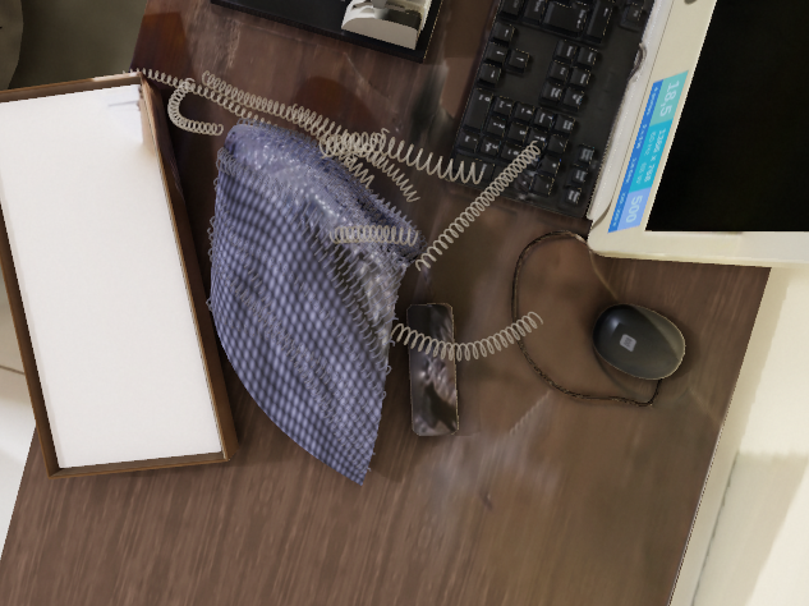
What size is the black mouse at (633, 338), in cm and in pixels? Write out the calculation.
True size ≈ 7.8 cm
Edge pixels: (597, 320), (681, 362)
Size in the image = √((681 - 597)² + (362 - 320)²) = 94 px
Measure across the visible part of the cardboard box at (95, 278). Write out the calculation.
True size ≈ 16.8 cm
Edge pixels: (7, 298), (196, 256)
Size in the image = √((196 - 7)² + (298 - 256)²) = 194 px
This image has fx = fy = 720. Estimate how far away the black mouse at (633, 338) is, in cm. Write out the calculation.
Depth = focal length × true size / size in the image = 720 × 7.8 / 94 = 59.7 cm
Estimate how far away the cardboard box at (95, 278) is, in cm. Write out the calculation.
Depth = focal length × true size / size in the image = 720 × 16.8 / 194 = 62.4 cm
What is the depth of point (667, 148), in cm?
56.9
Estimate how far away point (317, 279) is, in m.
0.561
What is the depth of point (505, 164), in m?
0.640
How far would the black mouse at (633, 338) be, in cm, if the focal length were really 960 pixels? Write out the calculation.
Depth = focal length × true size / size in the image = 960 × 7.8 / 94 = 79.7 cm
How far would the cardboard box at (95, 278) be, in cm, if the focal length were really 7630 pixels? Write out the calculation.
Depth = focal length × true size / size in the image = 7630 × 16.8 / 194 = 660.7 cm
